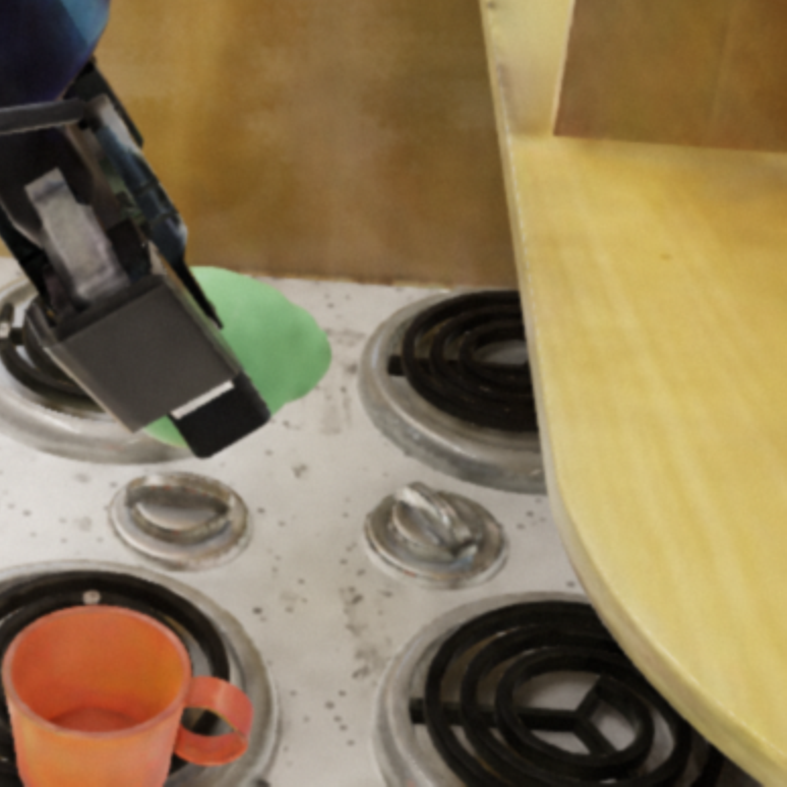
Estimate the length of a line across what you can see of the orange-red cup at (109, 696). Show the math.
True size: about 7.3 cm
Edges: (6, 696), (245, 696)
Apparent size = 245 - 6 = 239 px
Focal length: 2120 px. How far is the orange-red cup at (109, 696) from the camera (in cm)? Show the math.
Distance = focal length * true size / apparent size = 2120 * 7.3 / 239 = 64.8 cm
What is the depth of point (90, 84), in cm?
50.4
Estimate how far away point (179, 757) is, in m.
0.663
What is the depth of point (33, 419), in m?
0.820
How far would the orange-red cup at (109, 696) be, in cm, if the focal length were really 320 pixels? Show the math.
Distance = focal length * true size / apparent size = 320 * 7.3 / 239 = 9.8 cm
